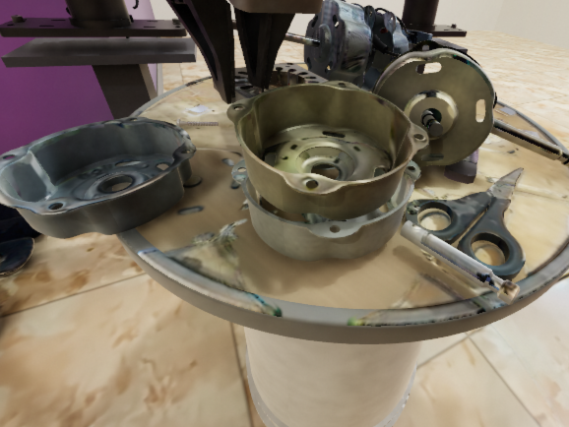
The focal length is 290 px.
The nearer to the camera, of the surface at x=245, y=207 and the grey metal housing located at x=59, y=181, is the surface at x=245, y=207.
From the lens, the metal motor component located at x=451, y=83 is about 14.9 cm away.
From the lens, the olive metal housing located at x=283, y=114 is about 17.7 cm away.
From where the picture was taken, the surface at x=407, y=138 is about 13.2 cm away.
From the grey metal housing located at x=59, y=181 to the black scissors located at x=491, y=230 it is 25.7 cm.
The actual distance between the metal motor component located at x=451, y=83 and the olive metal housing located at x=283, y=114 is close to 10.4 cm.
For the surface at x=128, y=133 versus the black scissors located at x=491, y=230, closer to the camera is the black scissors located at x=491, y=230.
